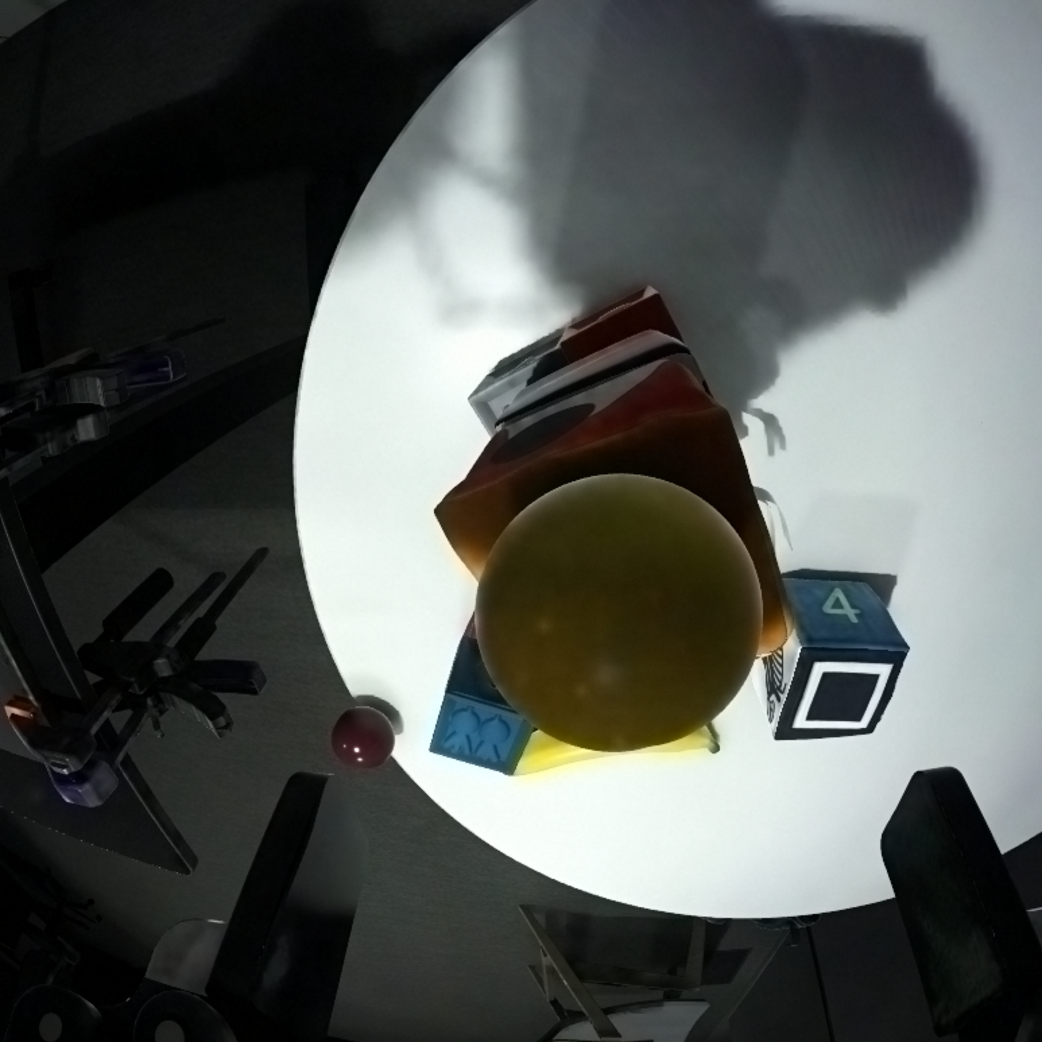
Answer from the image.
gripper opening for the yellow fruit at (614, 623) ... 56mm
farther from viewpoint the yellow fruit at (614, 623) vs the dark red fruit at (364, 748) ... the dark red fruit
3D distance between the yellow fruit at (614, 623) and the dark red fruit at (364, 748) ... 401mm
